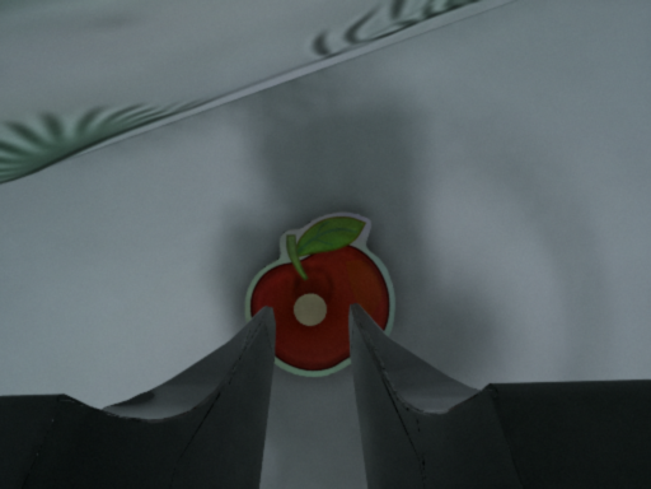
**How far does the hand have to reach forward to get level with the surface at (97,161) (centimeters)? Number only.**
5.8

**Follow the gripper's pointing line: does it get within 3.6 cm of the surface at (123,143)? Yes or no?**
no

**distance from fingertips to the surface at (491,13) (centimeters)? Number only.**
13.1

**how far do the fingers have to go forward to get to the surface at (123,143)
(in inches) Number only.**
2.4

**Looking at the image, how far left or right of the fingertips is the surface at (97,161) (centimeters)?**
8.5 to the left

